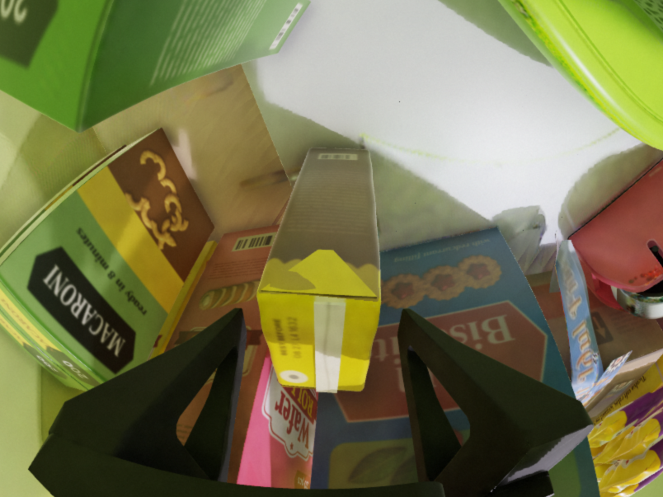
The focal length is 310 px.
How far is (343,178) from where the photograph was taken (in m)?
0.147

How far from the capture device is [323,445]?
0.441ft

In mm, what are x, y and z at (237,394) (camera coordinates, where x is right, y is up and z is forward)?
(-33, -52, 97)

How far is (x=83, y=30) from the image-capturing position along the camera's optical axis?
2.4 centimetres

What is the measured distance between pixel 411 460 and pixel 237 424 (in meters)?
0.081

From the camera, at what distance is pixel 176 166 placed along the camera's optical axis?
189mm

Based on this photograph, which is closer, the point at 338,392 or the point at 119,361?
the point at 119,361

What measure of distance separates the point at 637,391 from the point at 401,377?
0.294 meters

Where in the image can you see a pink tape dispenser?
(657, 211)

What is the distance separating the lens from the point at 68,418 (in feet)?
0.115

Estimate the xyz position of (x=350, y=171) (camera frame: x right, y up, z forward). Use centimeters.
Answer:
(1.0, 4.0, 15.5)

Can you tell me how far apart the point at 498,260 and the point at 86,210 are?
9.56 inches

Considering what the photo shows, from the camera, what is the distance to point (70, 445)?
31 mm

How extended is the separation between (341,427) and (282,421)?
0.101ft

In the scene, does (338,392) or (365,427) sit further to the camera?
(338,392)

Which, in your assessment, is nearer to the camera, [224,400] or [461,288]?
[224,400]

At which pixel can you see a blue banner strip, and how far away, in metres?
(582, 327), 0.162 metres

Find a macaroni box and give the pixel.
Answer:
(79, 302)

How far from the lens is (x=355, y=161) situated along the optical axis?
0.165 meters

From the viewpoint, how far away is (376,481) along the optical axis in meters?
0.112
